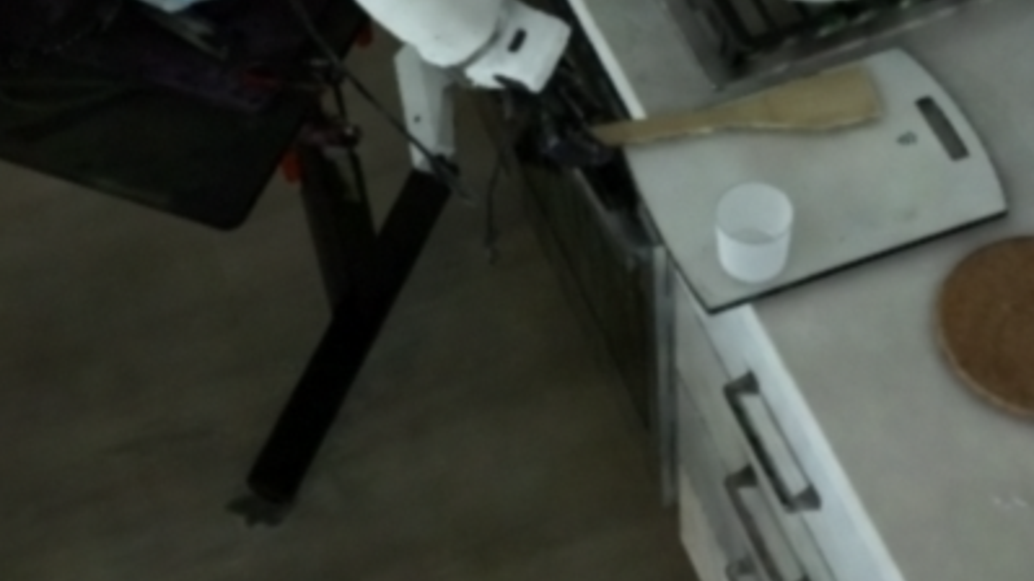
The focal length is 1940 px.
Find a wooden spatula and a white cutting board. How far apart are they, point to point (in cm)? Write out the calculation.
Wooden spatula: pixel (825, 102), depth ≈ 182.0 cm
White cutting board: pixel (838, 201), depth ≈ 175.4 cm
Difference in the image plane ≈ 9.0 cm
Depth difference = 182.0 − 175.4 = 6.6 cm
Total distance = √(difference in the image plane² + depth difference²) = √(9.0² + 6.6²) = 11.2 cm
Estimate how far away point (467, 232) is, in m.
2.964
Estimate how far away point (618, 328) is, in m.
2.358
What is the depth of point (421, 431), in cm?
274.8
